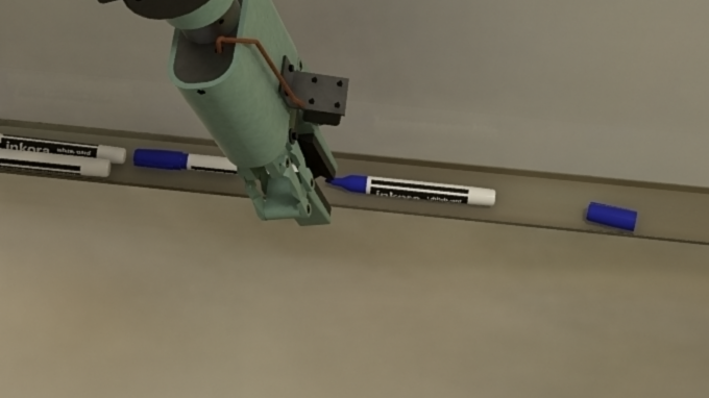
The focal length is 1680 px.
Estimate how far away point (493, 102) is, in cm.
124.0
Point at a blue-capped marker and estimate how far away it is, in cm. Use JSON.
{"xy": [221, 165], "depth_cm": 125.9}
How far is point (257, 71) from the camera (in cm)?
99.3
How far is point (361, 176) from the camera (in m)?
1.25
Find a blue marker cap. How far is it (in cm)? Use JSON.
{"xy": [621, 221], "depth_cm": 123.9}
